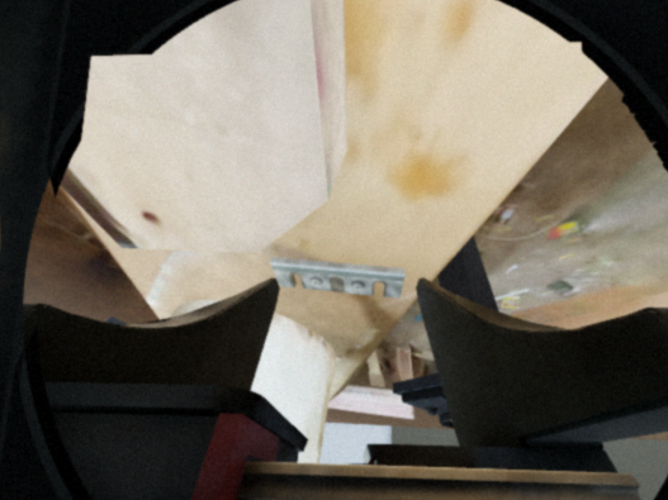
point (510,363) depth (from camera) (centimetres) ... 6.6
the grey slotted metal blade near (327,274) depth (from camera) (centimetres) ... 15.7
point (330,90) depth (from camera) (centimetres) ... 5.9
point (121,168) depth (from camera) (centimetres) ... 7.8
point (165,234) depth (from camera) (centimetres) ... 10.0
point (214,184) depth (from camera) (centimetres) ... 7.5
